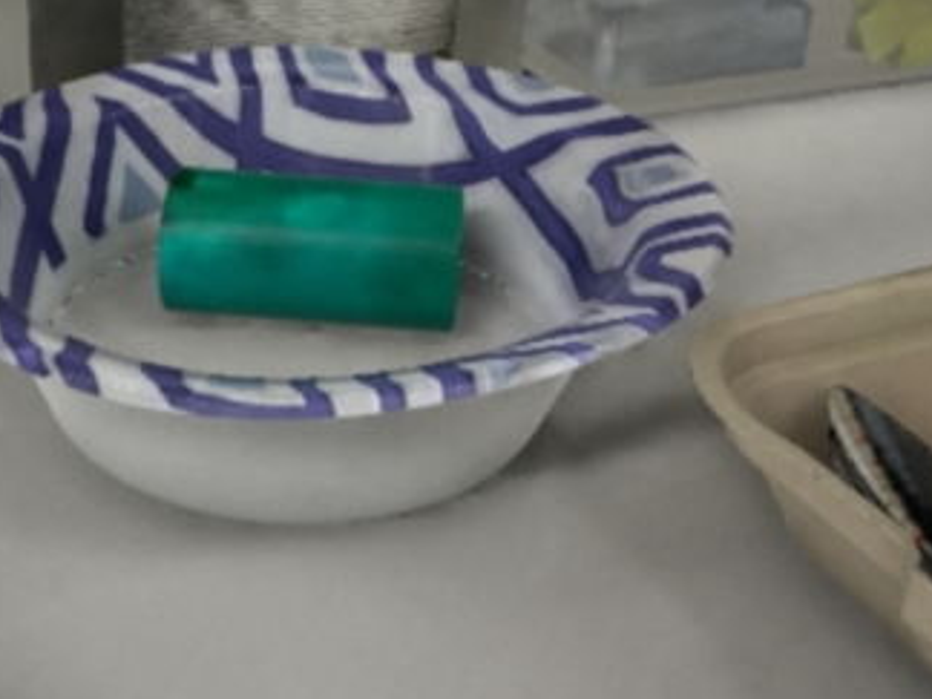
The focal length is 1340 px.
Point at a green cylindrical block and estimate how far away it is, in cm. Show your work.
Position in the image: (320, 274)
Endpoints: (158, 237), (459, 260)
Span in the image = √((459 - 158)² + (260 - 237)²) = 302 px
Actual span ≈ 5.9 cm
Distance from the camera = focal length × actual span / span in the image = 1340 × 5.9 / 302 = 26.2 cm
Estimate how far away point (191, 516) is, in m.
0.225
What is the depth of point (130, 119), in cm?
29.4
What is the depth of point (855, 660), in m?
0.202
